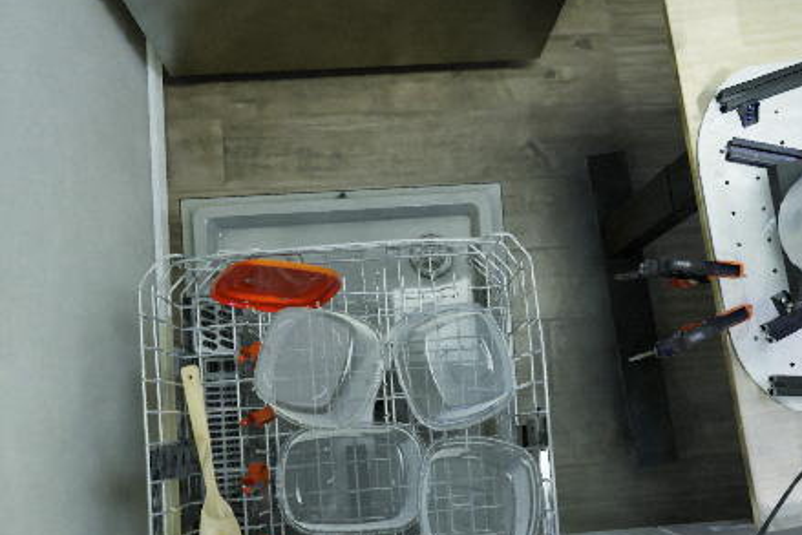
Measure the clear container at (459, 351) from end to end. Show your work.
Actual size ≈ 18.2 cm
Edges: (434, 307), (473, 425)
Size in pixels = √((473 - 434)² + (425 - 307)²) = 124 px
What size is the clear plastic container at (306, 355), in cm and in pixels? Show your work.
Actual size ≈ 17.0 cm
Edges: (259, 353), (379, 383)
Size in pixels = √((379 - 259)² + (383 - 353)²) = 124 px
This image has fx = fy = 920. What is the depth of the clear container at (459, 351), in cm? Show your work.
Depth = focal length · actual size / size in pixels = 920 · 18.2 / 124 = 135.0 cm
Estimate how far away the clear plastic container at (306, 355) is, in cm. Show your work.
Depth = focal length · actual size / size in pixels = 920 · 17.0 / 124 = 126.1 cm
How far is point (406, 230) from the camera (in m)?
1.733
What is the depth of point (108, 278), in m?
1.447
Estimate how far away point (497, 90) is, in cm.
195.2
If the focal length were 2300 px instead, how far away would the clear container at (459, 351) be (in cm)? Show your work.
Depth = focal length · actual size / size in pixels = 2300 · 18.2 / 124 = 337.6 cm
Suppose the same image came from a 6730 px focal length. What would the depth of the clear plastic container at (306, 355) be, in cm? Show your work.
Depth = focal length · actual size / size in pixels = 6730 · 17.0 / 124 = 922.7 cm
